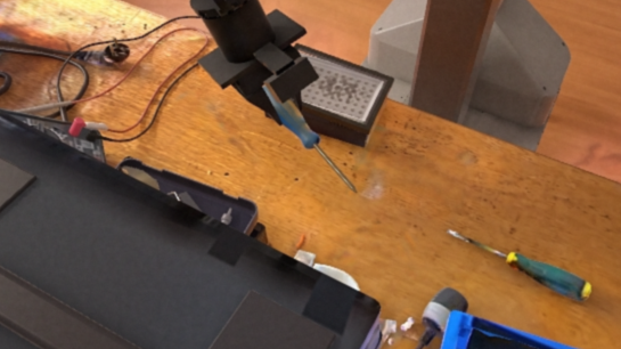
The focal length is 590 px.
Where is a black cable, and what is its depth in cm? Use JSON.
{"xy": [109, 51], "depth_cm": 80.9}
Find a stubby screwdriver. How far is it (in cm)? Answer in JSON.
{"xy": [450, 298], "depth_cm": 60.2}
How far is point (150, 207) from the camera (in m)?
0.434
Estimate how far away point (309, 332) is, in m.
0.380
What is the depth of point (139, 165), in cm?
67.0
